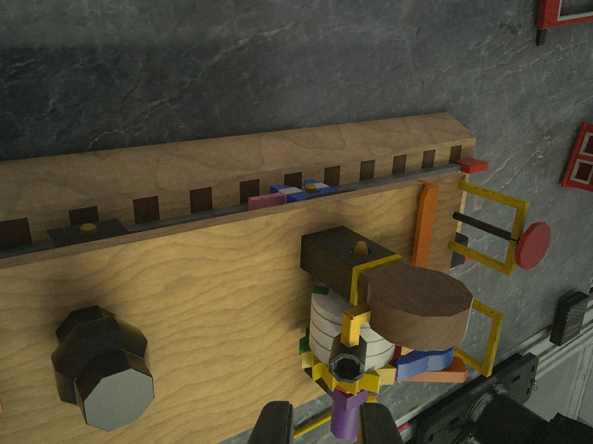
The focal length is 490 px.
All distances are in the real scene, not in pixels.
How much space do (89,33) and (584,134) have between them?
0.468 metres

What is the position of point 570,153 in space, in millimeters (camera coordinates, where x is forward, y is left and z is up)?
(508, -281, 70)

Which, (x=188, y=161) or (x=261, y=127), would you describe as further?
(x=261, y=127)

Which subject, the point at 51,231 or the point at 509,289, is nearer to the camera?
the point at 51,231

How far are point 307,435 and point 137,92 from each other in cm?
30.9

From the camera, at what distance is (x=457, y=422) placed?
53.0cm

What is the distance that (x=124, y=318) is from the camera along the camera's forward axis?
182 millimetres

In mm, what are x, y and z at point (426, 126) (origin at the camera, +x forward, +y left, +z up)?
(353, -93, 69)

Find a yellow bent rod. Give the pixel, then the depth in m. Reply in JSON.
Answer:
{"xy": [313, 424], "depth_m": 0.402}

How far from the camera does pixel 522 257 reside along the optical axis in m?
0.236

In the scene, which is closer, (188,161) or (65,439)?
(65,439)

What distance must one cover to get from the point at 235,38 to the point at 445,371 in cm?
19.6

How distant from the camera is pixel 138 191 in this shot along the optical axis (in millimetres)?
230

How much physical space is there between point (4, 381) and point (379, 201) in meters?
0.168

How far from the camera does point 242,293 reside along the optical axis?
209mm

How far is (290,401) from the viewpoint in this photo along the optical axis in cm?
25.0

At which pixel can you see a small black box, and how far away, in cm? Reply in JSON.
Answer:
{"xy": [577, 304], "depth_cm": 61.0}

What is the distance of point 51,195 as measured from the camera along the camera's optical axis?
8.42 inches

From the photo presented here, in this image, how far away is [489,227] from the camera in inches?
10.17
